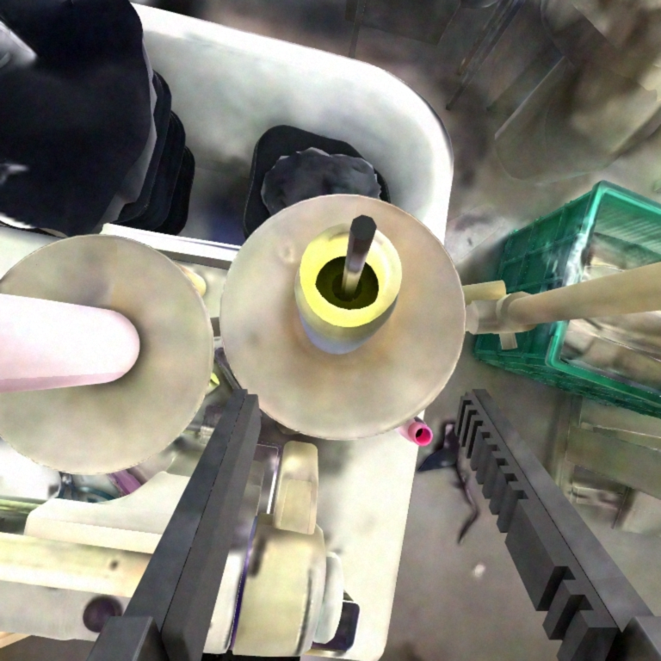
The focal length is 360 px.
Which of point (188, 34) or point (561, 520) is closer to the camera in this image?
point (561, 520)

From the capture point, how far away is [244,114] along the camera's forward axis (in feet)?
2.17

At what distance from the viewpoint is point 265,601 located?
0.30 metres

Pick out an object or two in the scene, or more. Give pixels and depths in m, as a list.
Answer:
- pink spool [112,342]: 0.181 m

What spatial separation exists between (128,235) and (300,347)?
1.389 feet

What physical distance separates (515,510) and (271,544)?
31.9cm

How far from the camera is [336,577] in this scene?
33.3cm

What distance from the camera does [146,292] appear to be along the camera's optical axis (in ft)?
0.69

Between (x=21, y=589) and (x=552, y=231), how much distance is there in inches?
52.64

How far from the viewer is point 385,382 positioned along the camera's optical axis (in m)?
0.20

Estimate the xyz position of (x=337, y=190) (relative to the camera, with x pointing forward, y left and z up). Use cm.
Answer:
(57.9, -1.2, 22.3)

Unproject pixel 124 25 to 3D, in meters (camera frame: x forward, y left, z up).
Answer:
(0.476, 0.271, 0.401)

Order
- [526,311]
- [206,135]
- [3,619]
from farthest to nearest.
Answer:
[206,135] → [3,619] → [526,311]

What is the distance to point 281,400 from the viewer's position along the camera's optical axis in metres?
0.20

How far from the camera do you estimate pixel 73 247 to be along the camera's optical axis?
208 mm

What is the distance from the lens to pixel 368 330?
104 mm

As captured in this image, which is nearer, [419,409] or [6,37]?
[419,409]

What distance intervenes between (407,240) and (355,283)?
0.11 m
